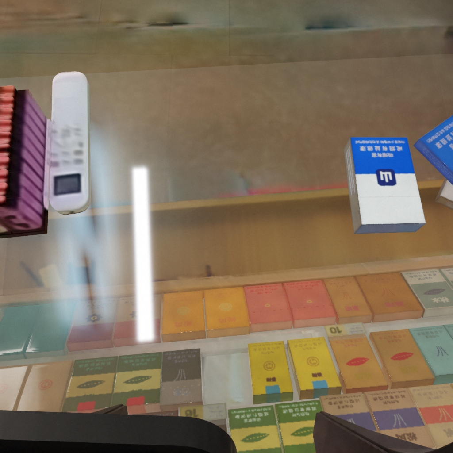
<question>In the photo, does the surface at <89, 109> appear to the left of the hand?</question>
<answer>yes</answer>
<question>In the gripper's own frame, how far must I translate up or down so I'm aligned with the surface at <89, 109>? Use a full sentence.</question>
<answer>The up/down offset of the surface at <89, 109> from the tool axis, in the gripper's own frame, is 44 millimeters up.</answer>
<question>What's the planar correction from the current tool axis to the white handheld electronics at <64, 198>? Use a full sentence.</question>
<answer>Aligning the claw with the white handheld electronics at <64, 198> in the end effector's frame takes 143 millimeters left and 16 millimeters down.</answer>
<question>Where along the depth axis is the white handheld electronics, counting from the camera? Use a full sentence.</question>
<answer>The white handheld electronics sit 374 millimeters from the camera.</answer>
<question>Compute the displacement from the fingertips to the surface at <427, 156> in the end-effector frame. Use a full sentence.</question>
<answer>Using the gripper's own axes, the move from the fingertips to the surface at <427, 156> is 177 millimeters right, 10 millimeters up and 279 millimeters forward.</answer>
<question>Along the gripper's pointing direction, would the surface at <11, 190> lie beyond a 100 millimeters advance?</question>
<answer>yes</answer>
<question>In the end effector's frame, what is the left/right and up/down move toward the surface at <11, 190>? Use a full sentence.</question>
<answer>Pointing the fingers straight at the surface at <11, 190> calls for a shift of 167 millimeters left and 6 millimeters up.</answer>
